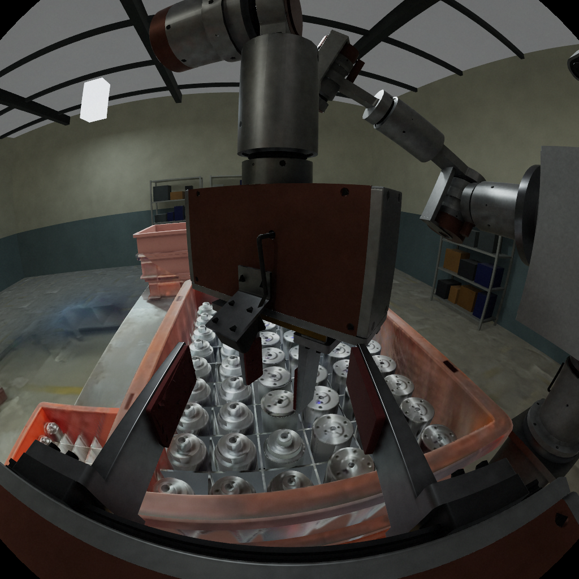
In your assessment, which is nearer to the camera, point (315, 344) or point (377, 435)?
point (377, 435)

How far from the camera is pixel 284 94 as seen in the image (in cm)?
11.9

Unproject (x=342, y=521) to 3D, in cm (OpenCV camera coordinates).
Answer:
(4.7, 20.3, 16.4)

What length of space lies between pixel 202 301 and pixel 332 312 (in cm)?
40.7

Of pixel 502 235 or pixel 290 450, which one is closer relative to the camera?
pixel 290 450

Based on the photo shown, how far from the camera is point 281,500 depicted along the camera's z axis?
11.9cm

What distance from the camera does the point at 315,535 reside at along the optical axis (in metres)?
0.166

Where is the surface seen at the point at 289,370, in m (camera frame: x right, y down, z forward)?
(0.000, 0.108, 0.339)

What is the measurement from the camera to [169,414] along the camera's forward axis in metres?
0.084

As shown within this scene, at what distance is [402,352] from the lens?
1.036ft

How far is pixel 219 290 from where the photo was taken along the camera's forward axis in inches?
7.55

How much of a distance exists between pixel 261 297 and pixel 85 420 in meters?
0.592

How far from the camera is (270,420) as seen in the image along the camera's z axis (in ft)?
0.777

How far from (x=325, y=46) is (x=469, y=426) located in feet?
1.818

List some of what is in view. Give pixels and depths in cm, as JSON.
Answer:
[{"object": "stepped metal cylinder", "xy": [234, 445], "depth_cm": 19.5}]

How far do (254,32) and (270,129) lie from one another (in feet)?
0.305

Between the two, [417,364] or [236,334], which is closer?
[236,334]

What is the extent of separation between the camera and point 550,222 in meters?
0.218
